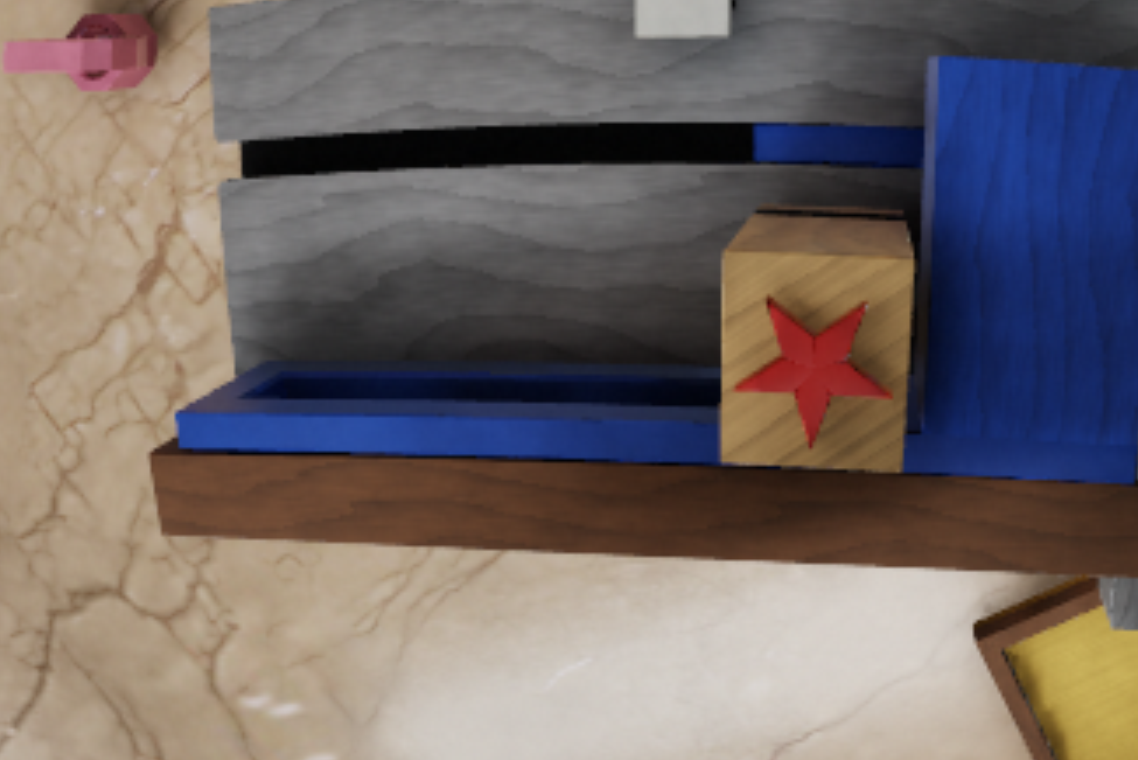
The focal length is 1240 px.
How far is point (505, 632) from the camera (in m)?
0.387
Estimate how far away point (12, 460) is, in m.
0.383
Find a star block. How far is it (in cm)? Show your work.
Position in the image: (793, 295)
Opposite edges: (721, 333), (909, 341)
Span in pixels = √((909 − 721)² + (341 − 333)²) = 188 px
Actual span ≈ 2.2 cm
Distance = focal length × actual span ÷ span in pixels = 1240 × 2.2 ÷ 188 = 14.5 cm
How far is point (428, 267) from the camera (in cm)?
19.5
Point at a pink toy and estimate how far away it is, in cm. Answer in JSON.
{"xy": [85, 50], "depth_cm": 28.3}
